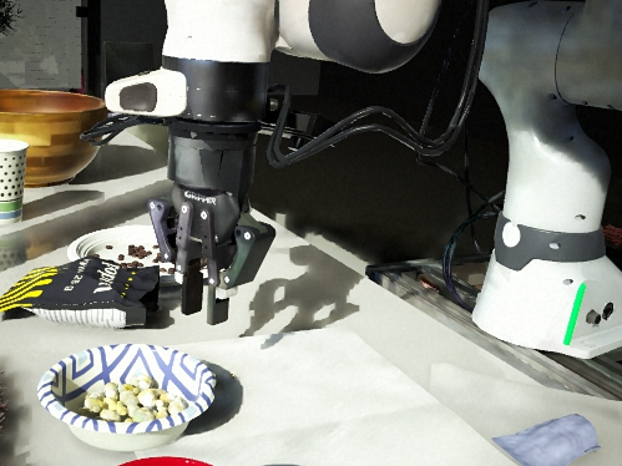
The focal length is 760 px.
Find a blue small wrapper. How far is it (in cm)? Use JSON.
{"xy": [559, 445], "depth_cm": 62.1}
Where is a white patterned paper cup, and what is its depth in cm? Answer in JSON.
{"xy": [6, 170], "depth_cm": 111.1}
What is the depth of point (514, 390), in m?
0.739
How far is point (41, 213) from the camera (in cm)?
121.1
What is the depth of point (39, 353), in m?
0.757
